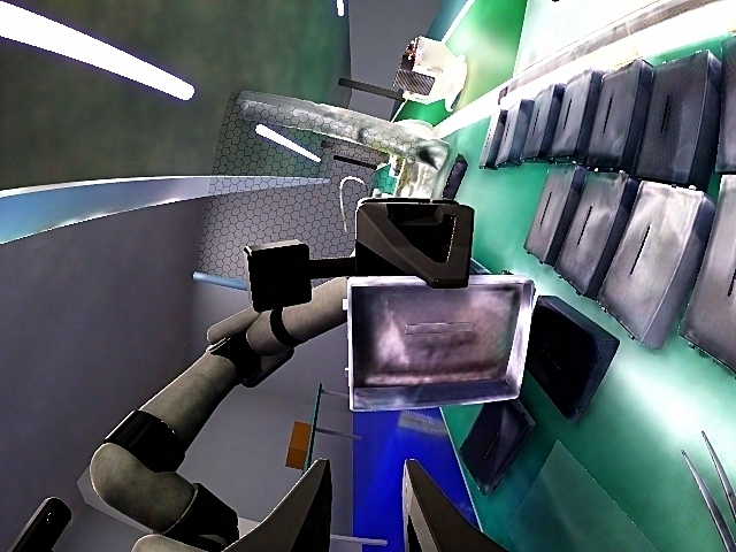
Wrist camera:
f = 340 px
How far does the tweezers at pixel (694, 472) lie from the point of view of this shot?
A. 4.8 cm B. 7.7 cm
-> B.
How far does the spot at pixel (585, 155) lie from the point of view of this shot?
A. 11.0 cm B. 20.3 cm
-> B.
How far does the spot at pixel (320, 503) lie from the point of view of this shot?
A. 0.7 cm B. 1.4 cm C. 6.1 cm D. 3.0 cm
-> C.
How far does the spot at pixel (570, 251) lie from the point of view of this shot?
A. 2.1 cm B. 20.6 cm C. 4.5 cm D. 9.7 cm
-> B.
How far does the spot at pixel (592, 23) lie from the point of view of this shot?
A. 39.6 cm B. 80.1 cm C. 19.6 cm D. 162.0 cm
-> C.
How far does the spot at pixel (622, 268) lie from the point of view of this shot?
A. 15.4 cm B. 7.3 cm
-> A.
